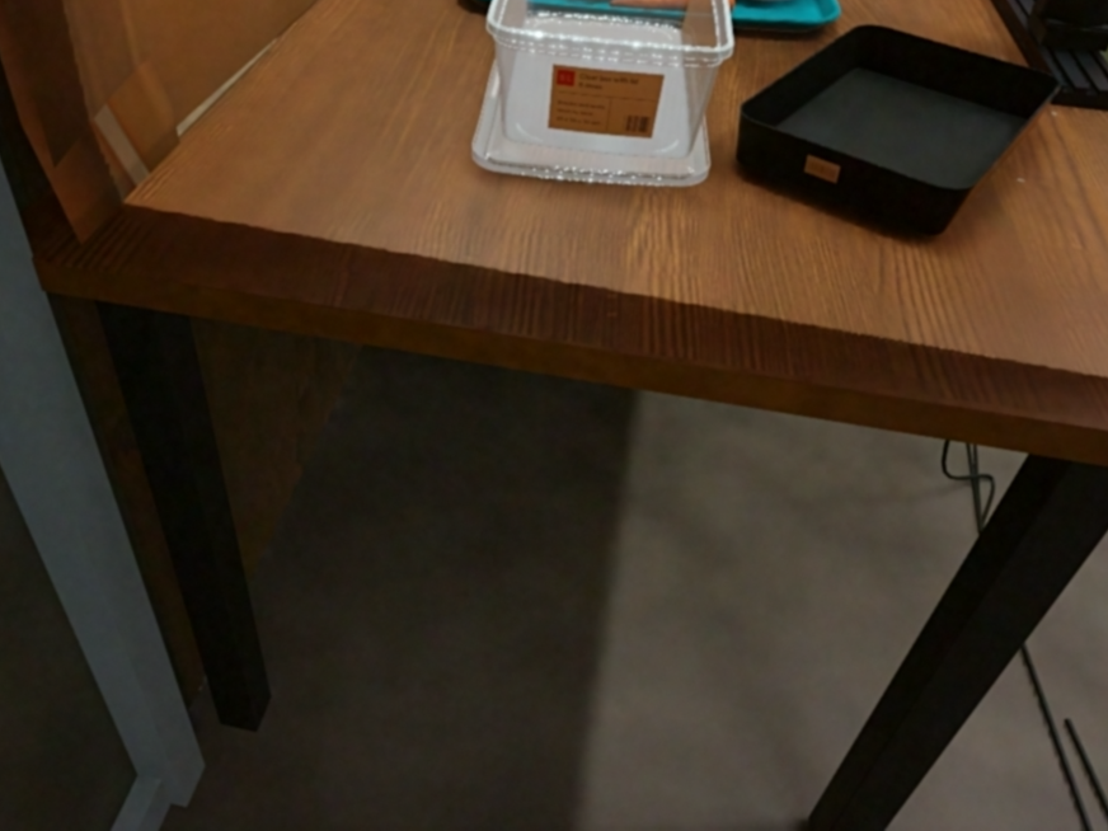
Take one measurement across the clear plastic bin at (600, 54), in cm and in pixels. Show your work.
Real size ≈ 18.4 cm
Opposite edges: (486, 21), (733, 44)
Apparent size = √((733 − 486)² + (44 − 21)²) = 248 px
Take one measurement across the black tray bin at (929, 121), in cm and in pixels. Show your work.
Real size ≈ 19.5 cm
Opposite edges: (782, 76), (1005, 161)
Apparent size = √((1005 − 782)² + (161 − 76)²) = 239 px
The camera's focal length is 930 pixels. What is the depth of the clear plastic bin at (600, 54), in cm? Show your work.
Depth = focal length × real size / apparent size = 930 × 18.4 / 248 = 69.0 cm
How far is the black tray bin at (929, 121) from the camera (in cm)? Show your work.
Depth = focal length × real size / apparent size = 930 × 19.5 / 239 = 75.9 cm
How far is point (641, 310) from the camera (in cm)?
61.5
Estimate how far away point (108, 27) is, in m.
0.665
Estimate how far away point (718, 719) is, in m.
1.190
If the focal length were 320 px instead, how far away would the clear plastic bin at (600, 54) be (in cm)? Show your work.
Depth = focal length × real size / apparent size = 320 × 18.4 / 248 = 23.7 cm
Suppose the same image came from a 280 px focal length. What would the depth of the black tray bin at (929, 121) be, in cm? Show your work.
Depth = focal length × real size / apparent size = 280 × 19.5 / 239 = 22.8 cm
